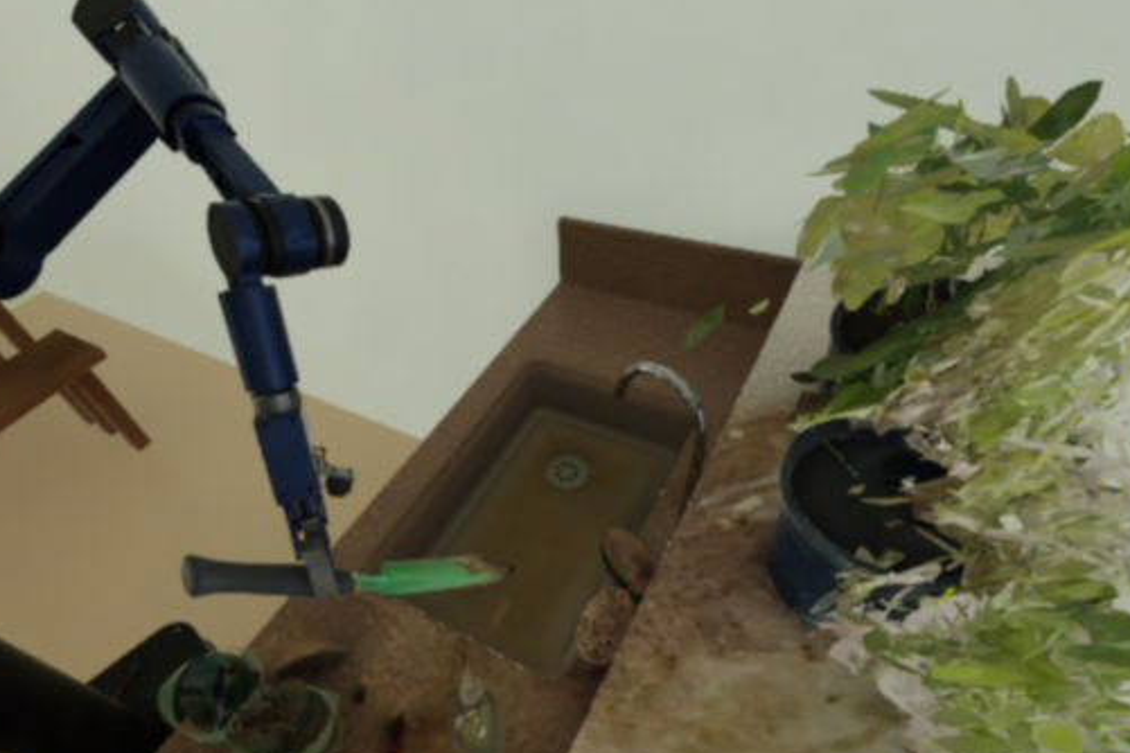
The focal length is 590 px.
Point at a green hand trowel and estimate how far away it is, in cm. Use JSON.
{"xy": [483, 571], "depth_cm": 66.9}
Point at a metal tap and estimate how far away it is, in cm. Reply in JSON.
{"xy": [621, 384], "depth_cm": 81.7}
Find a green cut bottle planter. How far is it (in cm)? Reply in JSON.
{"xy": [233, 684], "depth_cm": 67.6}
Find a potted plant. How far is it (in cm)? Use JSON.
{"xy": [955, 208], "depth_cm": 51.1}
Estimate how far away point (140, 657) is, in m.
1.398
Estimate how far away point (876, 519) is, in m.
0.492
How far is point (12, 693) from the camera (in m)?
0.939
